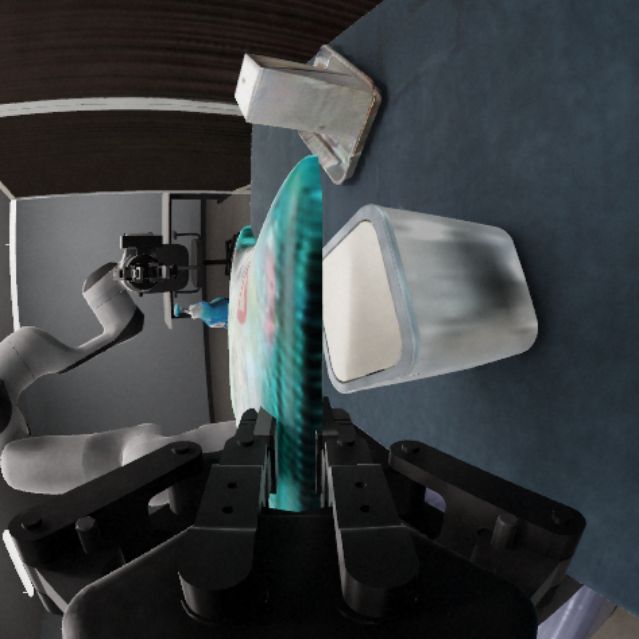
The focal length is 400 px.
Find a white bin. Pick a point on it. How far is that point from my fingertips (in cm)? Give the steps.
Where the fingertips would meet: at (295, 426), depth: about 15.1 cm
White bin: at (440, 322), depth: about 28.5 cm
Forward = object depth - fingertip depth = 28.5 - 15.1 = 13.4 cm
Right of the fingertips: about 9.6 cm
Down from the fingertips: about -4.0 cm
Total distance = sqrt(forward^2 + right^2 + down^2) = sqrt(13.4^2 + 9.6^2 + (-4.0)^2) = 17.0 cm
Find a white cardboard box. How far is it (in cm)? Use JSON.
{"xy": [285, 100], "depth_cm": 50.2}
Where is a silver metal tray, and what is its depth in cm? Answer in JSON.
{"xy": [343, 159], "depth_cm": 64.8}
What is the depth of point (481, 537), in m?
0.08
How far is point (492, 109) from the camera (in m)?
0.36
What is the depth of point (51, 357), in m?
0.70
